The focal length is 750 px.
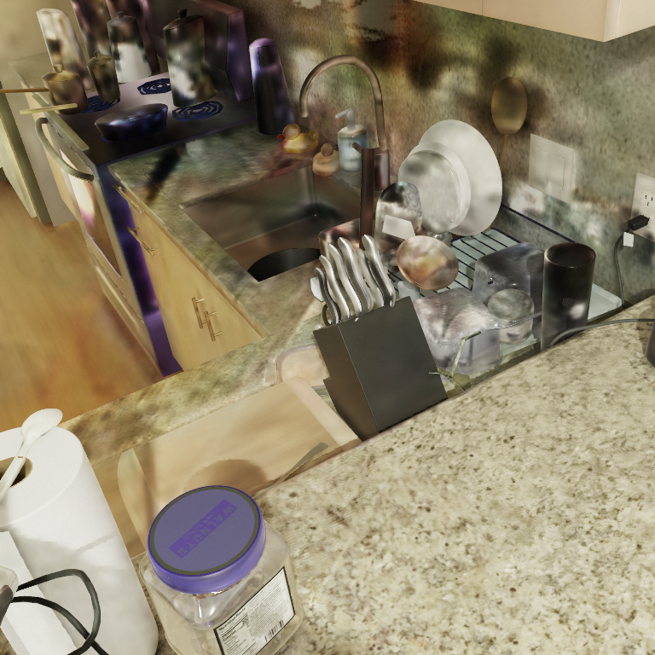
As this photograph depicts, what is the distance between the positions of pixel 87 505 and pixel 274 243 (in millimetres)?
1538

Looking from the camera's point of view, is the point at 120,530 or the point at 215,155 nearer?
the point at 120,530

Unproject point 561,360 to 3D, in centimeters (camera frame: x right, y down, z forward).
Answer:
(35.8, 5.0, 114.5)

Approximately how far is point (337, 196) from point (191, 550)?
1.517 metres

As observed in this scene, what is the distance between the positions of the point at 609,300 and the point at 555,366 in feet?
1.244

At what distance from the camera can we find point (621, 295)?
141.3 centimetres

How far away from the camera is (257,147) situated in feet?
7.481

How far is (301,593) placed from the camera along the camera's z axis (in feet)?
2.832

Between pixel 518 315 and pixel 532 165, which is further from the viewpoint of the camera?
pixel 532 165

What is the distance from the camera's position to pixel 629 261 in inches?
54.65

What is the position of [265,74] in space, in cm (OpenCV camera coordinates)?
(-18.5, -75.6, 224.0)

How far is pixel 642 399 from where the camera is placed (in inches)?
41.59

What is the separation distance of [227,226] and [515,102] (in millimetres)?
943

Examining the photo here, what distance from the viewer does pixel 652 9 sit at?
2.937 feet

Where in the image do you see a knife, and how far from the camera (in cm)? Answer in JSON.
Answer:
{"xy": [324, 260], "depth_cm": 114.7}

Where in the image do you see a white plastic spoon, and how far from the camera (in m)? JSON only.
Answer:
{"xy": [48, 416], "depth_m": 0.722}

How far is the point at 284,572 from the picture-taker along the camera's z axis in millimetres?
761

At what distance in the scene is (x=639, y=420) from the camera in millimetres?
1025

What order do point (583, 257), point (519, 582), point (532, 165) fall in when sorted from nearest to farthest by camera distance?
point (519, 582)
point (583, 257)
point (532, 165)
